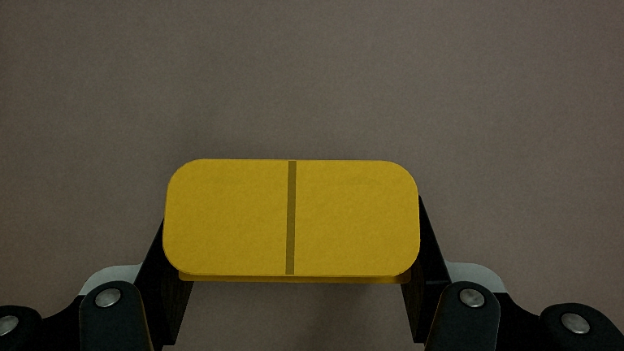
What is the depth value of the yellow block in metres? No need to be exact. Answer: 0.10
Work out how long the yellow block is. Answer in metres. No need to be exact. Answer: 0.06
